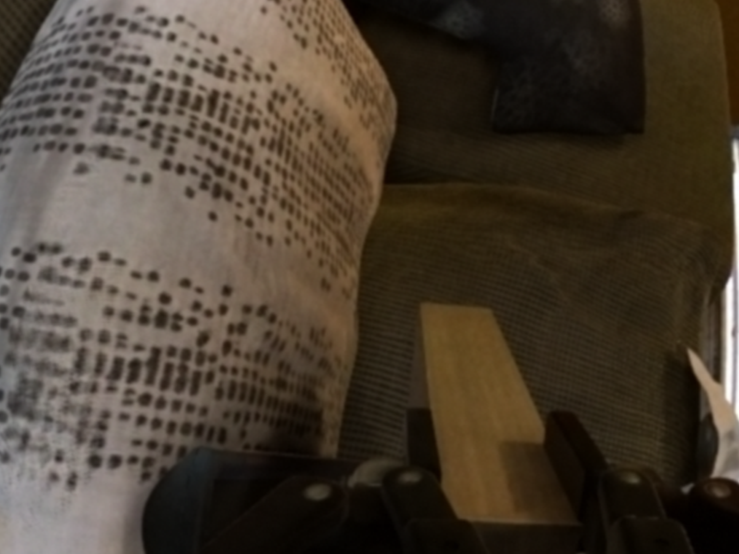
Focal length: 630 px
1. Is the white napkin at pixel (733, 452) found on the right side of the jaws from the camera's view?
Yes
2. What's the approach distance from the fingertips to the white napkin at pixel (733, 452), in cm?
About 29.3 cm, forward only.
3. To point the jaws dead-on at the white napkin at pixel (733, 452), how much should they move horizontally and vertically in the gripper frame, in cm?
The gripper should go 27.6 cm to the right and 17.3 cm down.
